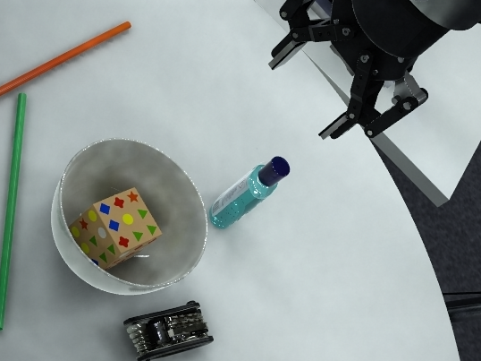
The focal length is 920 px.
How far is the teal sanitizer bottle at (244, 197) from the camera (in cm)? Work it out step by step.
True size ≈ 3.4 cm
Endpoints: (234, 184), (253, 208)
Apparent size = √((253 - 234)² + (208 - 184)²) = 31 px
Depth = focal length · true size / apparent size = 920 · 3.4 / 31 = 100.9 cm
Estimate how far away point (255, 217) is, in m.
1.05
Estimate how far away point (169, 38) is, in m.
1.09
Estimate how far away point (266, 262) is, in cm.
103.6
